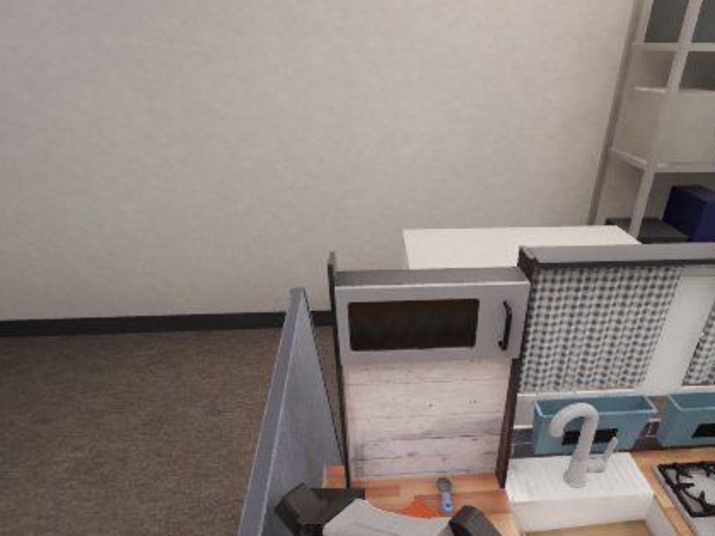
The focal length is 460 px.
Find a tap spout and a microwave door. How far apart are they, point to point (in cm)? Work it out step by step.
Tap spout: at (557, 427), depth ≈ 92.6 cm
Microwave door: at (442, 311), depth ≈ 79.4 cm
Offset across the image ≈ 32.8 cm
Depth offset = 92.6 - 79.4 = 13.2 cm
Total distance = √(offset across the image² + depth offset²) = √(32.8² + 13.2²) = 35.4 cm
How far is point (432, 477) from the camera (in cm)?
105.5
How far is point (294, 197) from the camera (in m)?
2.27
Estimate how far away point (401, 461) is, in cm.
102.3
